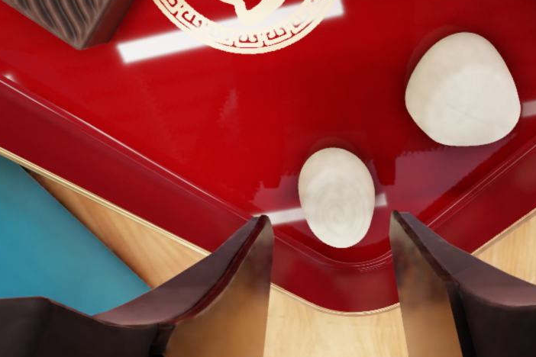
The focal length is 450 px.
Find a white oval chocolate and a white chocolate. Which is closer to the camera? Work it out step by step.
White oval chocolate: at (350, 192), depth ≈ 15.0 cm
White chocolate: at (446, 101), depth ≈ 12.3 cm
Comparison: 12.3 < 15.0
Answer: white chocolate
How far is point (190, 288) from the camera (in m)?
0.089
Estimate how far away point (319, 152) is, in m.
0.152
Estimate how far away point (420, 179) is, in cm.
16.2
